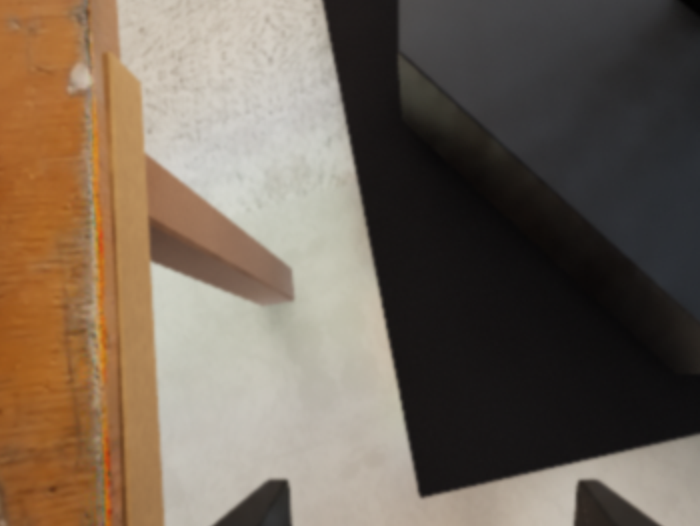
Checking: how far is the spot at <33, 145> from my camera right now? (Unit: millimetres)
=> Somewhere near 225 mm.
distance camera the spot at <51, 73>
(Unit: millimetres)
=> Looks like 229 mm.
Estimate the distance between the camera and the spot at <215, 295>. (Unit: millimetres)
=> It's 948 mm away.
Which is at a greater distance from the camera, the spot at <647, 525> or the spot at <257, 23>?
=> My answer is the spot at <257, 23>.
Range to the spot at <333, 241>? (Unit: millimetres)
=> Depth: 943 mm.
Would you say the spot at <365, 45> sits under 400 mm away from the camera? Yes or no?
=> No
In the actual world, the spot at <257, 23> is how far from the spot at <215, 295>? (Unit: millimetres)
=> My estimate is 417 mm.
What's the length of the vector from the spot at <51, 73> to the spot at <333, 241>? (Unit: millimetres)
=> I get 719 mm.
